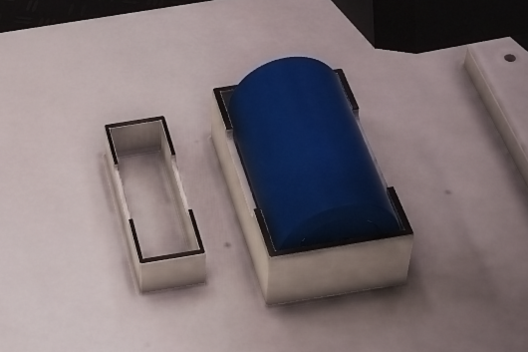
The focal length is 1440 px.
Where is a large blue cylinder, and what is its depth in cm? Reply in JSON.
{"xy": [296, 194], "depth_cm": 37.1}
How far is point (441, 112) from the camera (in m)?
0.429
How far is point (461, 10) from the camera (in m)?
0.245
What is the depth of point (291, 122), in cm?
38.5
